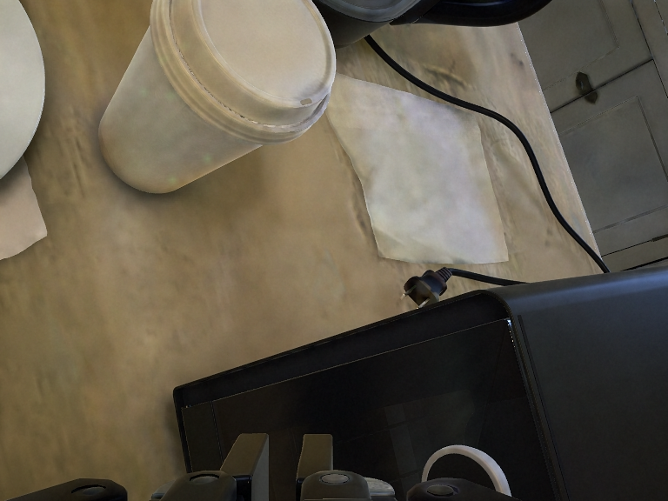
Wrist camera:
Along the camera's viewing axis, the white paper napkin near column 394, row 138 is 53cm out.
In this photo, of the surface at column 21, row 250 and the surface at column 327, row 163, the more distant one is the surface at column 327, row 163.
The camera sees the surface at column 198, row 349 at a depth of 38cm.
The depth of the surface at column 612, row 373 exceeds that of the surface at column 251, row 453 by 9cm.
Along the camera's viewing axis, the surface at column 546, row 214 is 63cm out.
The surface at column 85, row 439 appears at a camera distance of 33cm.
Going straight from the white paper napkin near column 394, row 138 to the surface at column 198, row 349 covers 24cm.
